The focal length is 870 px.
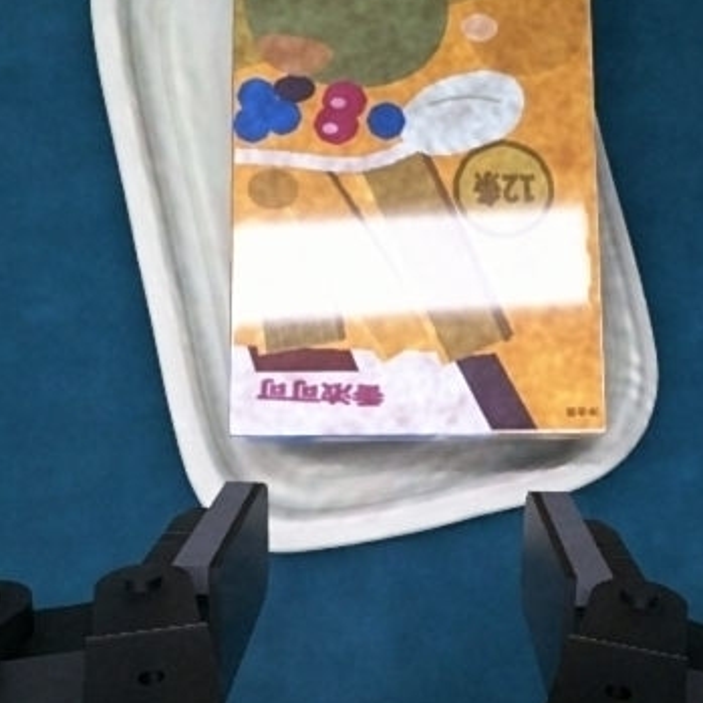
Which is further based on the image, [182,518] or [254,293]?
[254,293]

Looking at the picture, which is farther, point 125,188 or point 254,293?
point 125,188

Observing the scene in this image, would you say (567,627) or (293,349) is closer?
(567,627)

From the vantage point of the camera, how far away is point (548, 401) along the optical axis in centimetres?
20.0

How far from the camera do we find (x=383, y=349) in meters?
0.202

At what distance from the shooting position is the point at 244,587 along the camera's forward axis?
0.135 metres

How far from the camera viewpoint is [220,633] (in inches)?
4.70

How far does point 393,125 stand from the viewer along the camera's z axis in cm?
21.0

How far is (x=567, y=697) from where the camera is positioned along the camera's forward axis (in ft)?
0.254

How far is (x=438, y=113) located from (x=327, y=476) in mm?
96

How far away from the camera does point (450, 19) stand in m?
0.214

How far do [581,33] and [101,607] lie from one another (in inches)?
6.94

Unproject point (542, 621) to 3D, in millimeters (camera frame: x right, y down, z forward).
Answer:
(29, 42, 130)

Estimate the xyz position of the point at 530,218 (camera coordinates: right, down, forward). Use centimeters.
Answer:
(4.3, -3.2, 20.6)

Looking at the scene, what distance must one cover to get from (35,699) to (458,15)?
17.8 centimetres

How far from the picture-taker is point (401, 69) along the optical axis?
8.37 inches

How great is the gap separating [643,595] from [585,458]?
12.2 centimetres
